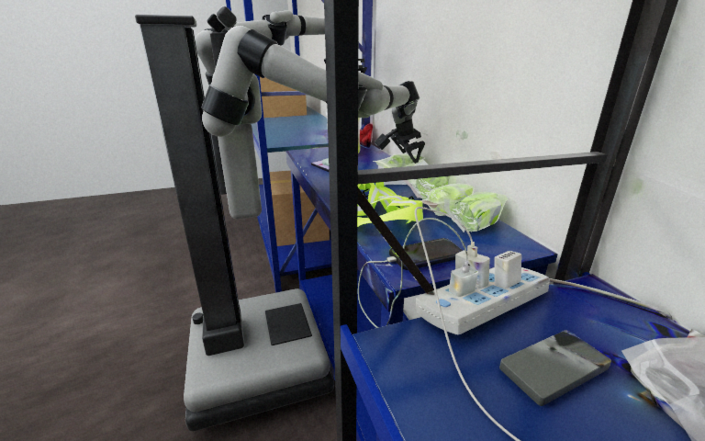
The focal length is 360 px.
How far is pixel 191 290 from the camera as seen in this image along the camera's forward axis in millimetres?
1931

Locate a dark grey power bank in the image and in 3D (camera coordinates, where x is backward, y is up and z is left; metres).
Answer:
(529, 370), at (-0.483, -0.201, -0.237)

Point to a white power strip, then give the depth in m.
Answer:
(455, 309), 0.562 m

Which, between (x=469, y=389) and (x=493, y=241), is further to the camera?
(x=493, y=241)

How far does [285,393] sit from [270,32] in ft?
3.932

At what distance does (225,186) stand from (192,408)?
69.3 cm

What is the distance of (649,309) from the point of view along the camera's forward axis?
62.2 cm

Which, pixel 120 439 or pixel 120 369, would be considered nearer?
pixel 120 439

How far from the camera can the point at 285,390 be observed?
1221mm

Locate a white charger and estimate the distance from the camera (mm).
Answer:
[475,262], 616 mm

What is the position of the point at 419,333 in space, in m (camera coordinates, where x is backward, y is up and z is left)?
(-0.570, -0.178, -0.105)

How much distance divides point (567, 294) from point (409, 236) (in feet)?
1.111

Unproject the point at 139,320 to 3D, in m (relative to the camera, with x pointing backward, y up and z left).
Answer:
(-1.720, -0.475, 1.013)

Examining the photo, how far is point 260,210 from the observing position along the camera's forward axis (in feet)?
3.593

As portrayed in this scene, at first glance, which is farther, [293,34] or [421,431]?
[293,34]

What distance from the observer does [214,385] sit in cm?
113.9

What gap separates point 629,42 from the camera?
0.597m

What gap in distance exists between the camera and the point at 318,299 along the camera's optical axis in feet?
5.571

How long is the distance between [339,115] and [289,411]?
118.2 cm

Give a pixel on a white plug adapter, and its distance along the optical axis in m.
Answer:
[507, 269], 0.610 m

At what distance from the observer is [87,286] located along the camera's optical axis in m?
1.969
